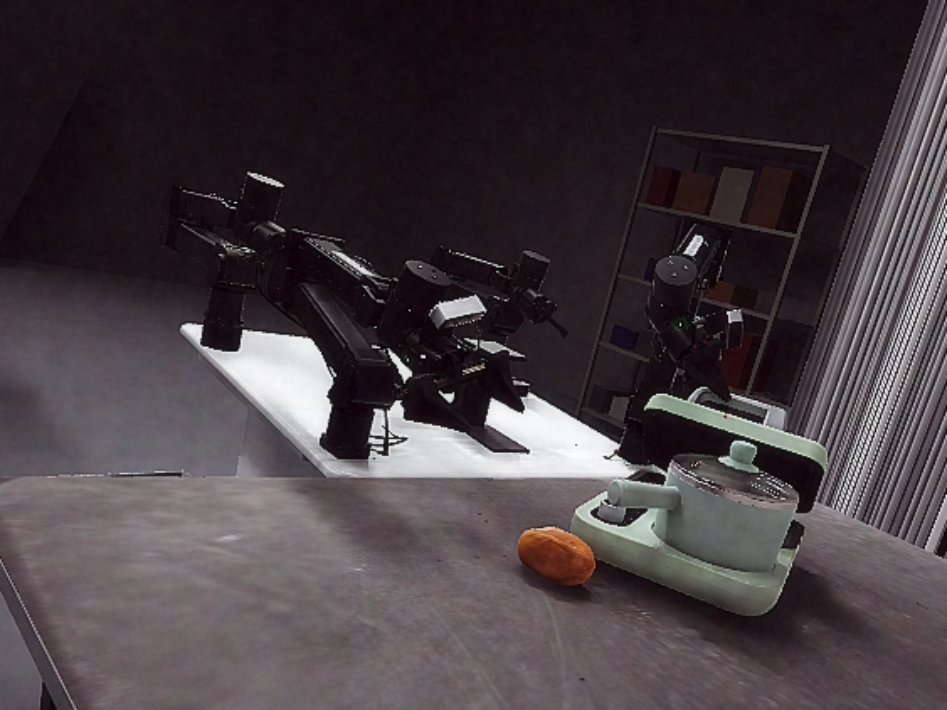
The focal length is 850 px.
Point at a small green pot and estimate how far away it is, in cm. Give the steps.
Location: (695, 503)
Opposite edges: (608, 487), (783, 541)
Apparent size = √((783 − 608)² + (541 − 487)²) = 183 px
Actual size ≈ 21.6 cm
Distance = focal length × actual size / apparent size = 850 × 21.6 / 183 = 100.3 cm
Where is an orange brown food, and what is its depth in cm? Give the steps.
Location: (549, 552)
Opposite edges: (520, 537), (591, 573)
Apparent size = √((591 − 520)² + (573 − 537)²) = 80 px
Actual size ≈ 9.2 cm
Distance = focal length × actual size / apparent size = 850 × 9.2 / 80 = 97.7 cm
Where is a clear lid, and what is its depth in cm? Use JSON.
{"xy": [749, 483], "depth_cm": 97.0}
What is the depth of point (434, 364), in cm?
101.7
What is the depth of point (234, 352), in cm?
152.7
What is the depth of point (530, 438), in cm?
154.3
